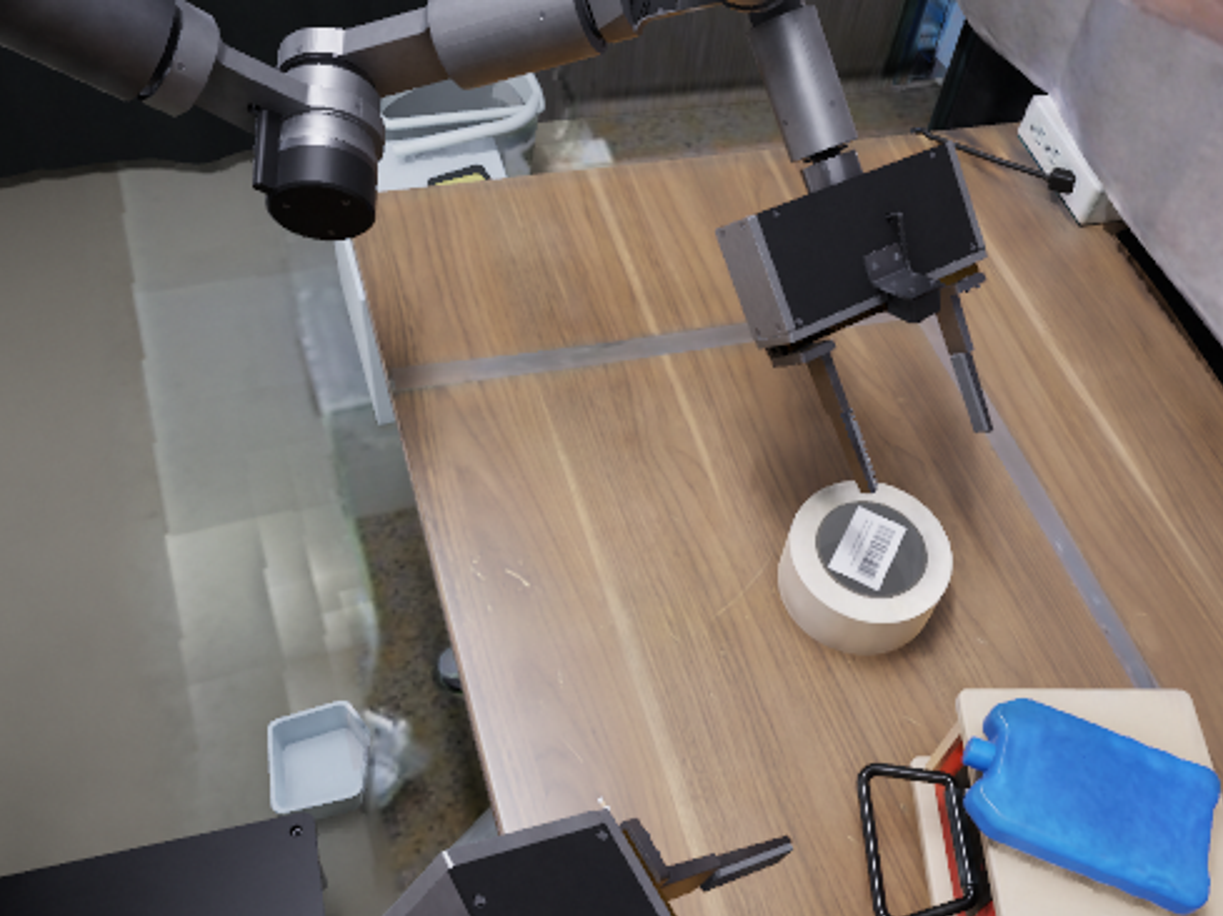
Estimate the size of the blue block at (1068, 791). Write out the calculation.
Real span ≈ 14.1 cm
Edges: (963, 751), (1210, 847)
Apparent span = √((1210 − 963)² + (847 − 751)²) = 265 px
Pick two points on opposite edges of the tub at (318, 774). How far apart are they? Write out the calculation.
Real span ≈ 13.2 cm
Edges: (270, 759), (370, 759)
Apparent span = 370 − 270 = 100 px
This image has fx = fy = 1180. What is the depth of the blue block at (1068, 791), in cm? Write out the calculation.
Depth = focal length × real span / apparent span = 1180 × 14.1 / 265 = 62.8 cm
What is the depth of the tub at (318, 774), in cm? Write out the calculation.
Depth = focal length × real span / apparent span = 1180 × 13.2 / 100 = 155.8 cm
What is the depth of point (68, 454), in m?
1.837
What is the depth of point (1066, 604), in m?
0.890
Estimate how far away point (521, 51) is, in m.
0.690
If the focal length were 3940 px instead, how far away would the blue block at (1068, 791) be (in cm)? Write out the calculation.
Depth = focal length × real span / apparent span = 3940 × 14.1 / 265 = 209.6 cm
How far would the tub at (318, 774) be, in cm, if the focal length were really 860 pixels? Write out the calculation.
Depth = focal length × real span / apparent span = 860 × 13.2 / 100 = 113.5 cm
